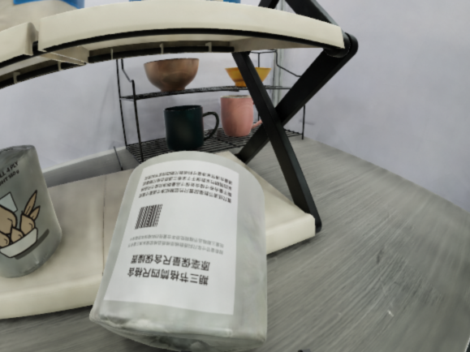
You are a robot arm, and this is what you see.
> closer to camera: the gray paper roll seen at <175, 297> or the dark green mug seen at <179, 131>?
Pretty sure it's the gray paper roll.
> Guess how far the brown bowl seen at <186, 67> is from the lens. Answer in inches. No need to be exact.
I'd say 17 inches.
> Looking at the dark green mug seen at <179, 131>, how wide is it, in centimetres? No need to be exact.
Roughly 12 centimetres.
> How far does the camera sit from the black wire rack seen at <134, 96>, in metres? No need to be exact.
Maybe 0.36 metres.
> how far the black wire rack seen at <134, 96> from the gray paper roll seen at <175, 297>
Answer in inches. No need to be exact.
Looks like 14 inches.
